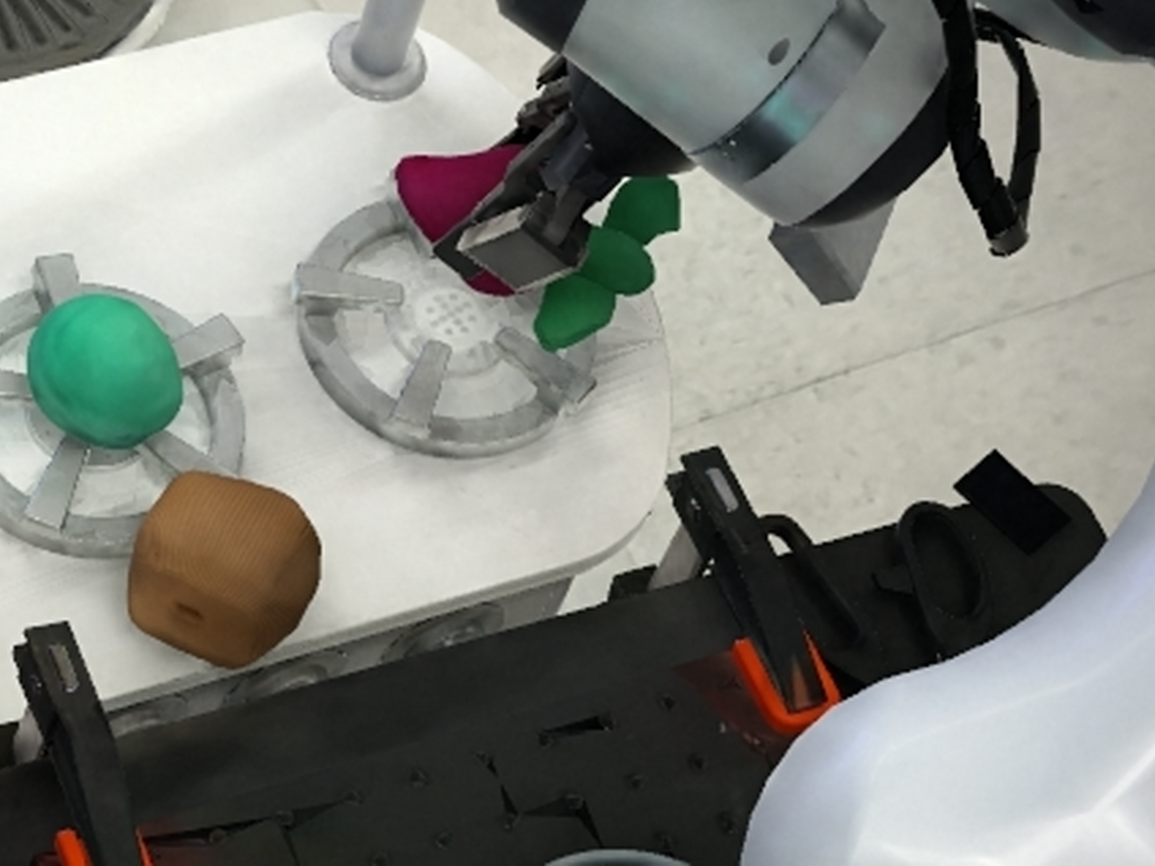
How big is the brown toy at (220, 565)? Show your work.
Physical size ≈ 7.9 cm
Edge pixels: (139, 525), (307, 609)
Size in the image = √((307 - 139)² + (609 - 525)²) = 188 px
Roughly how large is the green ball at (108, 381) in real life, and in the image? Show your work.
Physical size ≈ 6.8 cm
Edge pixels: (57, 305), (148, 441)
Size in the image = √((148 - 57)² + (441 - 305)²) = 164 px
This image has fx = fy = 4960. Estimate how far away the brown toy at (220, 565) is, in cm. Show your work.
Distance = focal length × physical size / size in the image = 4960 × 7.9 / 188 = 208.4 cm
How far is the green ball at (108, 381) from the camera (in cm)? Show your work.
Distance = focal length × physical size / size in the image = 4960 × 6.8 / 164 = 205.7 cm
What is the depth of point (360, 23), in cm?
221.4
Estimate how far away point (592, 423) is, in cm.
215.3
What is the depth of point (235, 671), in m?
2.06
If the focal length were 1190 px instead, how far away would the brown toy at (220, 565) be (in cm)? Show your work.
Distance = focal length × physical size / size in the image = 1190 × 7.9 / 188 = 50.0 cm
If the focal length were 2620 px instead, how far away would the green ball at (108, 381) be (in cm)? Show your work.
Distance = focal length × physical size / size in the image = 2620 × 6.8 / 164 = 108.6 cm
